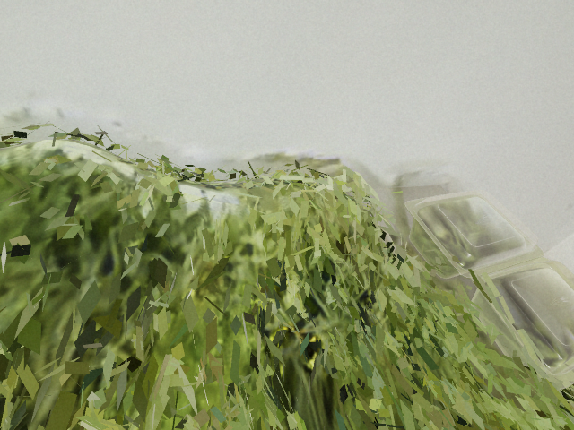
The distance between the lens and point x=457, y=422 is 0.228 m.
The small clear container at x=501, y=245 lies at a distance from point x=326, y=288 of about 0.225 m.
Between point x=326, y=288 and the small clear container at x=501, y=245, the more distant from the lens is the small clear container at x=501, y=245.
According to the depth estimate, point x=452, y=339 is 0.268 m from the camera.
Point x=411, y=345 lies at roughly 0.274 m from the camera.
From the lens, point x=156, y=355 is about 0.163 m away.
